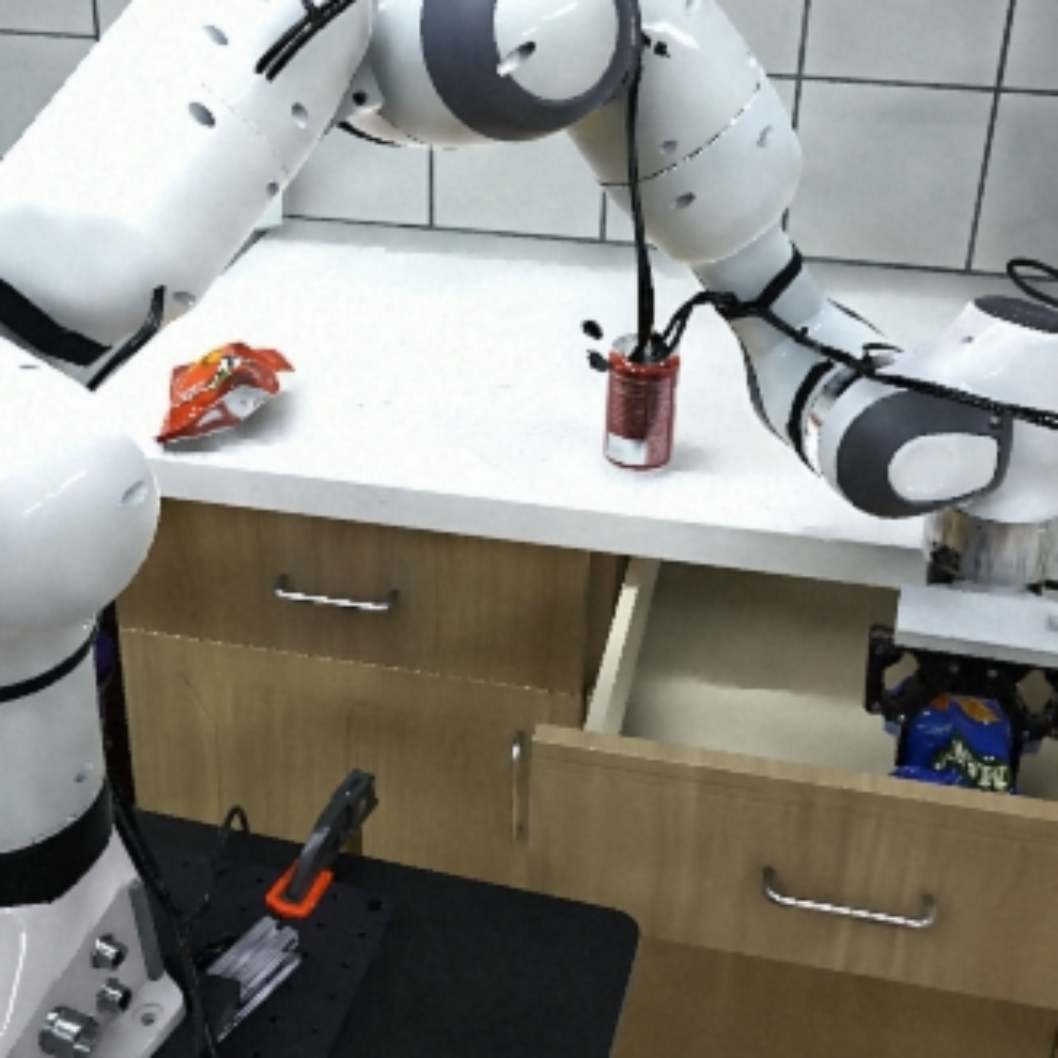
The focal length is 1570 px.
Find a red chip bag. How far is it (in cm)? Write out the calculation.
Location: (229, 399)
Edge pixels: (163, 414), (288, 359)
Size in the image = √((288 - 163)² + (414 - 359)²) = 137 px
Real size ≈ 11.9 cm
Depth = focal length × real size / size in the image = 1570 × 11.9 / 137 = 136.4 cm
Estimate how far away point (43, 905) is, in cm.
76.9
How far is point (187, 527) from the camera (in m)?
1.370
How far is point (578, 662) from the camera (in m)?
1.332
